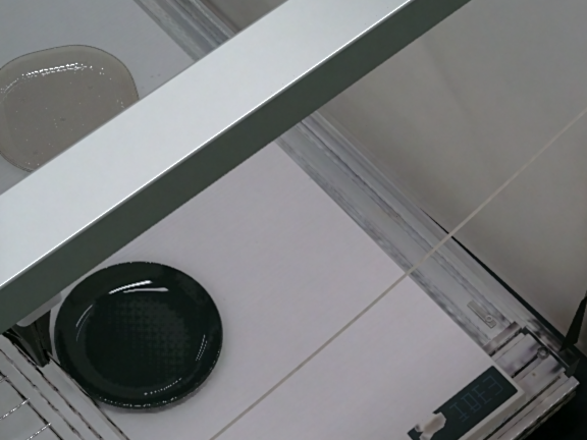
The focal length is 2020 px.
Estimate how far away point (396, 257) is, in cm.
197.0
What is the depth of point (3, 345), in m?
1.84
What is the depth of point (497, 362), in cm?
189.9
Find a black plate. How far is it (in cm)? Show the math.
Location: (106, 318)
Edges: (54, 335), (223, 335)
Size in the image = 223 − 54 = 169 px
Real size ≈ 15.3 cm
Distance = focal length × real size / size in the image = 2020 × 15.3 / 169 = 182.9 cm
